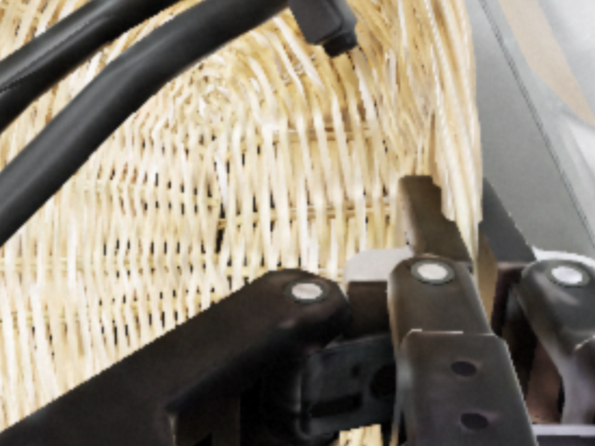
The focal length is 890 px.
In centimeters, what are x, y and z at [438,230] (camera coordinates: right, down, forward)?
(2.2, 0.1, 14.4)

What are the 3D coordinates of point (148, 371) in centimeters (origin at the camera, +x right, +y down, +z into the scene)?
(-1.7, 1.7, 10.1)

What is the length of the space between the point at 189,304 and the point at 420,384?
5.51 inches

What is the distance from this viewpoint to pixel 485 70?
211 millimetres

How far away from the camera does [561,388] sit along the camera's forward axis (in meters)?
0.127

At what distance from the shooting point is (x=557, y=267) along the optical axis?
5.04 inches

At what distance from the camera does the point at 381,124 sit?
8.18 inches

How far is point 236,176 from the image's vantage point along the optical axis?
0.729ft

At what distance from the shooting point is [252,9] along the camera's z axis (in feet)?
0.250

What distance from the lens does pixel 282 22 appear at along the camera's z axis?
223mm

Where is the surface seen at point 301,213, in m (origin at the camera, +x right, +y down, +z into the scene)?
(0.001, -0.002, 0.213)

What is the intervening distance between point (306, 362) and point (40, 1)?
159 millimetres

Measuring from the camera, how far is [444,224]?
147 millimetres

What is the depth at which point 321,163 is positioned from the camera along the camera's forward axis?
0.706 feet

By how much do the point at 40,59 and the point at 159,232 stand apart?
157 mm
